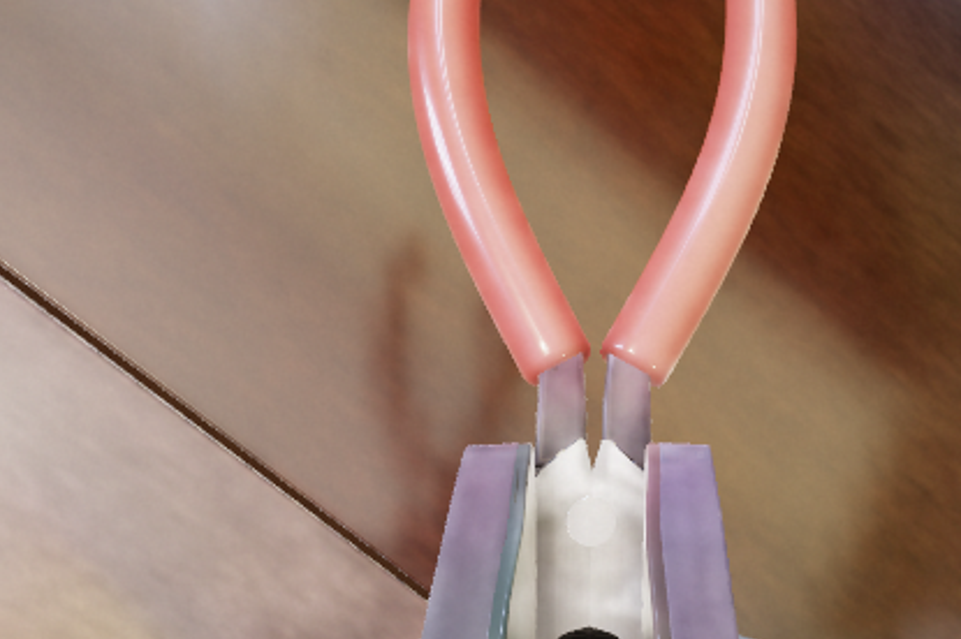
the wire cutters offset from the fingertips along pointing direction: 2.0 cm
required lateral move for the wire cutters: right
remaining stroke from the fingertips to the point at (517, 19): 16.5 cm
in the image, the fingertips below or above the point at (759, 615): above
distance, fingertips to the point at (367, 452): 11.6 cm
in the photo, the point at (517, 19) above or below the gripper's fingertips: above
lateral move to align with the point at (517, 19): left 2.1 cm
